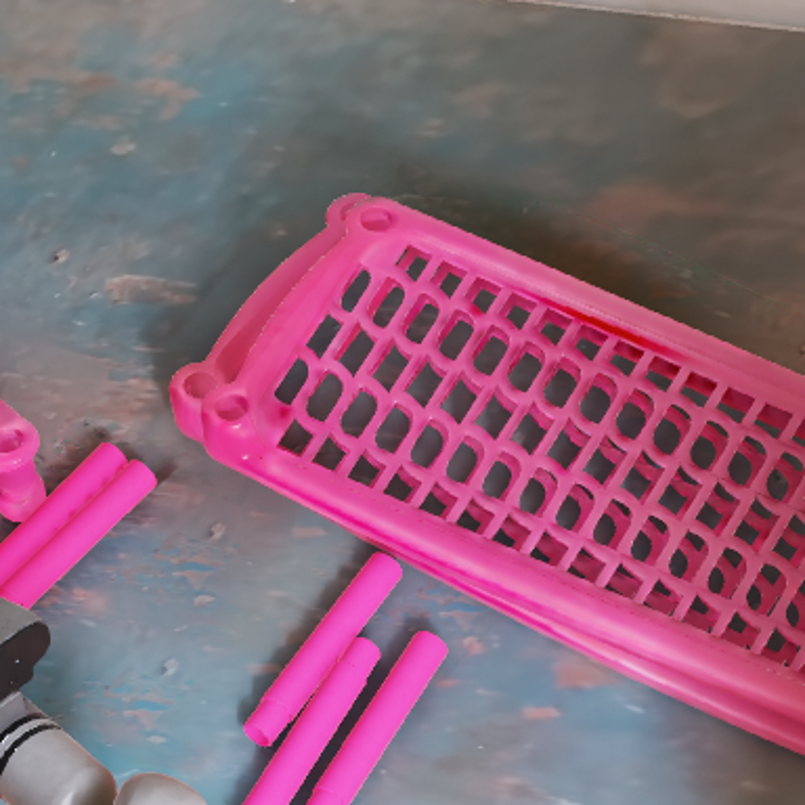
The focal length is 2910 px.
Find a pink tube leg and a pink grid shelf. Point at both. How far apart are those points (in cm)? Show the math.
Pink tube leg: pixel (363, 585), depth ≈ 204.3 cm
Pink grid shelf: pixel (240, 416), depth ≈ 211.3 cm
Gap in the image plane ≈ 14.9 cm
Depth gap = 211.3 - 204.3 = 7.0 cm
Distance = √(gap in the image plane² + depth gap²) = √(14.9² + 7.0²) = 16.5 cm
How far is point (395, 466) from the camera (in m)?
2.078
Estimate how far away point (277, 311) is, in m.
2.137
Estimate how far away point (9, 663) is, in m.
1.777
